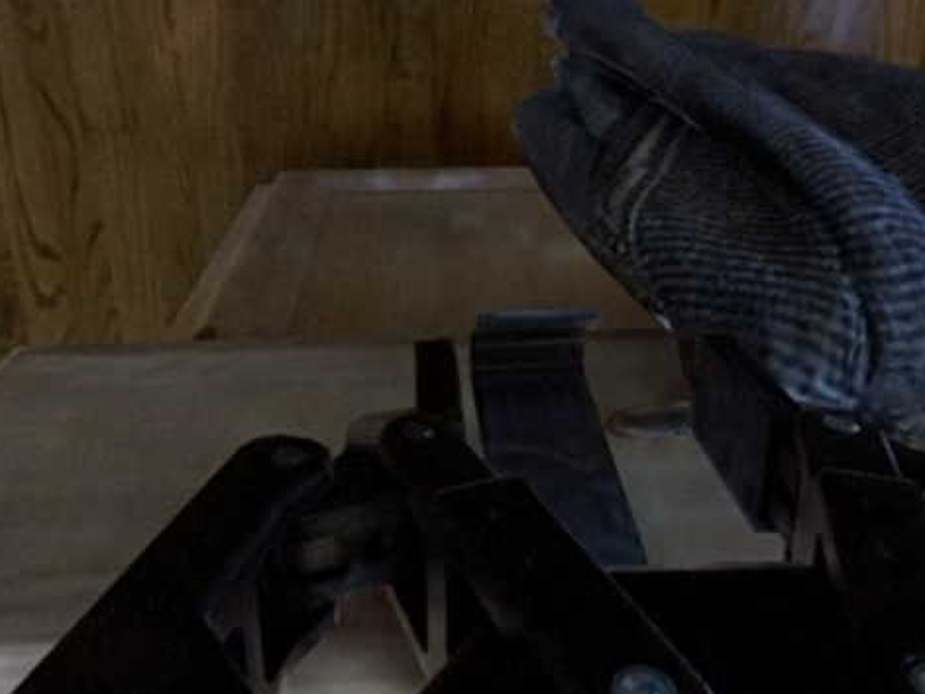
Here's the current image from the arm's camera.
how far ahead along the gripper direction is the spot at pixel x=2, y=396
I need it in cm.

~4.7 cm

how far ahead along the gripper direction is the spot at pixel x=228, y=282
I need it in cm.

~37.1 cm

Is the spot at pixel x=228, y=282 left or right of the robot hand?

Left

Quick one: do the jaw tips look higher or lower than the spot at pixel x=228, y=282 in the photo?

Lower

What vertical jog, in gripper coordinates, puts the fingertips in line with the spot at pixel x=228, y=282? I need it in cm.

9.3 cm down

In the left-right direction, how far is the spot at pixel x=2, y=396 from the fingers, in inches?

5.6 in to the left

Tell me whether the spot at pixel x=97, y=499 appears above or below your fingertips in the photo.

Below

